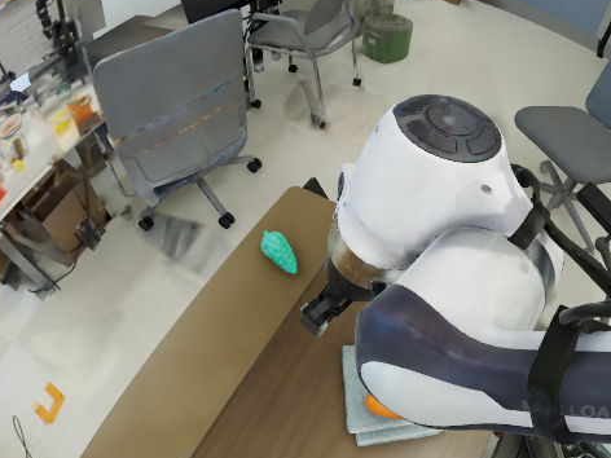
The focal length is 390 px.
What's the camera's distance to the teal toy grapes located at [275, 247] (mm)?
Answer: 621
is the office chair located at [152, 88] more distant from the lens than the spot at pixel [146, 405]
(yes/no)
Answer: Yes.
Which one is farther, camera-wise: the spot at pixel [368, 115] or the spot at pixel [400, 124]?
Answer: spot at pixel [368, 115]
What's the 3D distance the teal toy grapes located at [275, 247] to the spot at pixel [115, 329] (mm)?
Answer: 1182
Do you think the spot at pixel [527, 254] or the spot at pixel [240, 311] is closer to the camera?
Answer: spot at pixel [527, 254]
